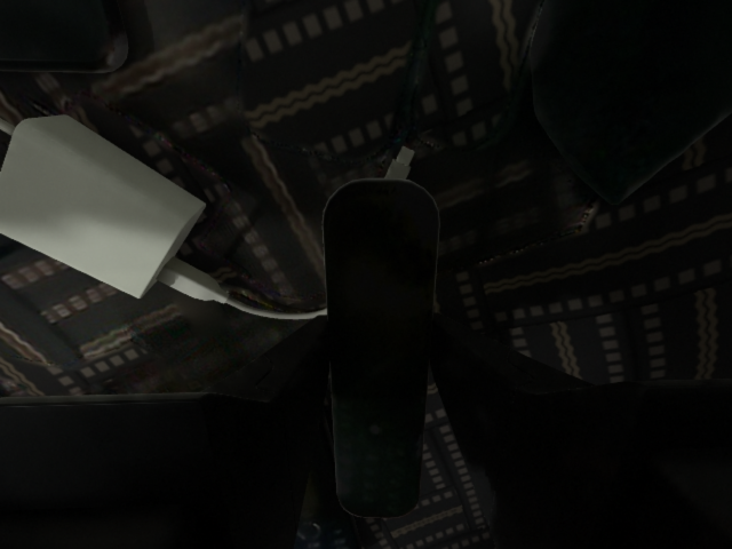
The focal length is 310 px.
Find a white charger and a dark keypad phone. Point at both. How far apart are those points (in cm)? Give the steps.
White charger: at (100, 213), depth ~ 11.4 cm
Dark keypad phone: at (375, 428), depth ~ 11.0 cm
Offset across the image ~ 12.5 cm
Depth offset = 11.4 - 11.0 = 0.4 cm
Straight-line distance = sqrt(offset across the image**2 + depth offset**2) = sqrt(12.5**2 + 0.4**2) = 12.5 cm
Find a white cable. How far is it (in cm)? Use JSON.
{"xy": [192, 279], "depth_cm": 14.2}
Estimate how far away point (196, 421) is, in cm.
3.3
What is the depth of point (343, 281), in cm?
9.1
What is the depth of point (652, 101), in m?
0.104
